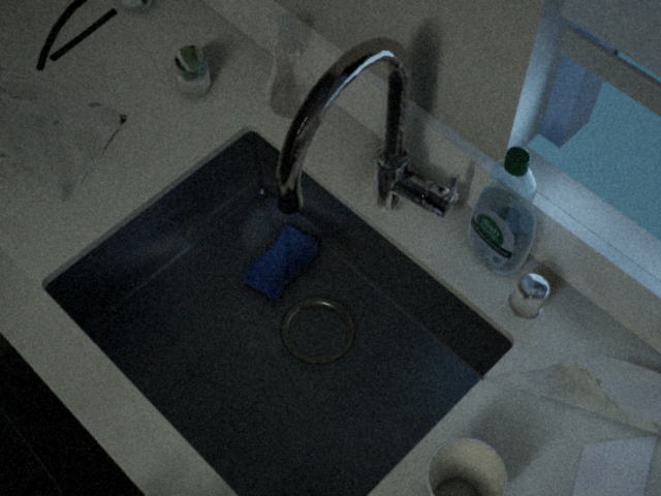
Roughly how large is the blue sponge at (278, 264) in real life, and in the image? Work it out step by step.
Real span ~ 12.9 cm
Edges: (257, 289), (306, 233)
Span in pixels = sqrt((306 - 257)**2 + (289 - 233)**2) = 74 px
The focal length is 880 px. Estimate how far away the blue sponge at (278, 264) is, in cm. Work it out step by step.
Depth = focal length * real span / span in pixels = 880 * 12.9 / 74 = 153.4 cm
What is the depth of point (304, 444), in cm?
129.7
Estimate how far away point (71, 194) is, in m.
1.299
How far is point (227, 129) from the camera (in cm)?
135.7
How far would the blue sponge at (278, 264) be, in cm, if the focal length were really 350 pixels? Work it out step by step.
Depth = focal length * real span / span in pixels = 350 * 12.9 / 74 = 61.0 cm
